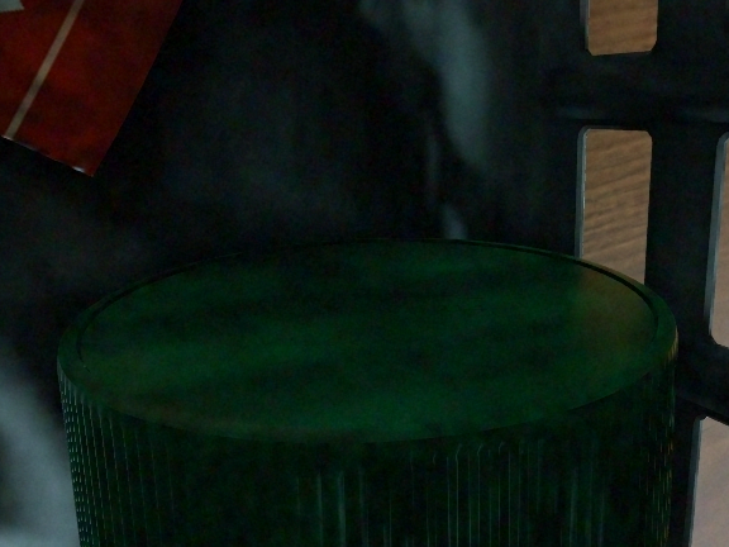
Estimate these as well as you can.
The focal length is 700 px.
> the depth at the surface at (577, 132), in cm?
Around 10.0 centimetres
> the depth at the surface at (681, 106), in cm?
Around 8.3 centimetres
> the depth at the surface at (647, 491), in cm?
Around 6.1 centimetres
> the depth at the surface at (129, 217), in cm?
Around 10.2 centimetres
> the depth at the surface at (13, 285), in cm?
Around 9.9 centimetres
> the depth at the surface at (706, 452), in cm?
Around 19.7 centimetres
